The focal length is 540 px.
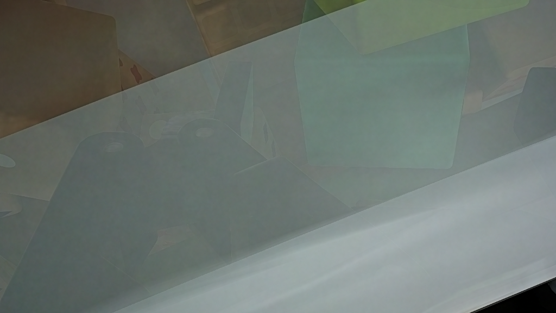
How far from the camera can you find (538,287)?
78 millimetres

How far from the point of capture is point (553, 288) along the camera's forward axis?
78 millimetres

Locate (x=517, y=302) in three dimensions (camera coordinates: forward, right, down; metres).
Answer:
(0.082, 0.037, 0.022)

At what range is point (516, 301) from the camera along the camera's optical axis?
8.3 cm

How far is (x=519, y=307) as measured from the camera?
8.2 centimetres

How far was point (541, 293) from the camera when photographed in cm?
7.7

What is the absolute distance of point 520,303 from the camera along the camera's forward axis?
81 mm

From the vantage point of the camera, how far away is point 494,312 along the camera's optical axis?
81 mm

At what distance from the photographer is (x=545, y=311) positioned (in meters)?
0.08

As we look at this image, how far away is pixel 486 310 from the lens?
0.08 metres

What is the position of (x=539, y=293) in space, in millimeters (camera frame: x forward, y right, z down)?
(77, 37, 19)

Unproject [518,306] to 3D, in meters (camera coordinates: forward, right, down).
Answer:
(0.082, 0.036, 0.023)
